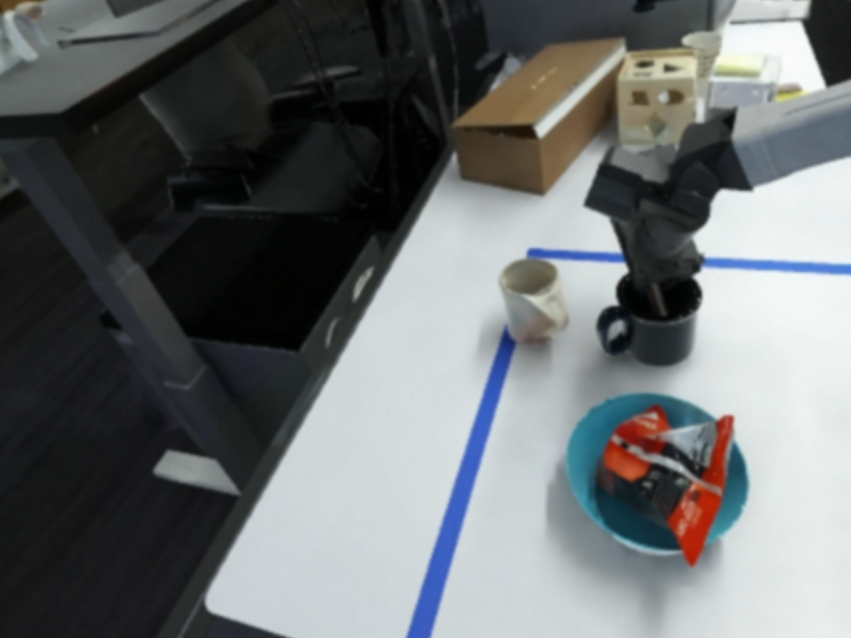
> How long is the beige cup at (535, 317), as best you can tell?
0.121 m
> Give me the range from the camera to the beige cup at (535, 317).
0.810 m
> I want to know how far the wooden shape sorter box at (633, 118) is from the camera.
1.191 m
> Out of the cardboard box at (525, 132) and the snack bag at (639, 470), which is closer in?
The snack bag
